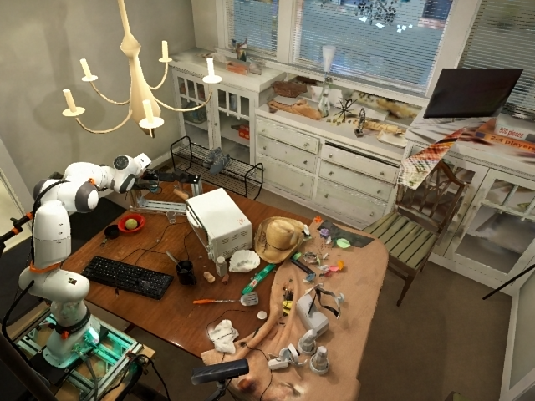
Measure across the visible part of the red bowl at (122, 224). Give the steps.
True size ≈ 14.2 cm
Edge pixels: (123, 231), (139, 214)
Size in the image = √((139 - 123)² + (231 - 214)²) = 23 px
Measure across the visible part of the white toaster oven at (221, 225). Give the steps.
True size ≈ 38.1 cm
Edge pixels: (203, 193), (236, 251)
Size in the image = √((236 - 203)² + (251 - 193)²) = 67 px
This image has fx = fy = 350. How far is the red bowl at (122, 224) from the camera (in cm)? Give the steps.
Depth = focal length · true size / size in the image = 350 · 14.2 / 23 = 216.1 cm
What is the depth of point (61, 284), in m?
1.209
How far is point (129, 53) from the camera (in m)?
1.078
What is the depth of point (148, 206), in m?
2.119
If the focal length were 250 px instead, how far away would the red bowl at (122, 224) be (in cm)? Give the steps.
Depth = focal length · true size / size in the image = 250 · 14.2 / 23 = 154.3 cm
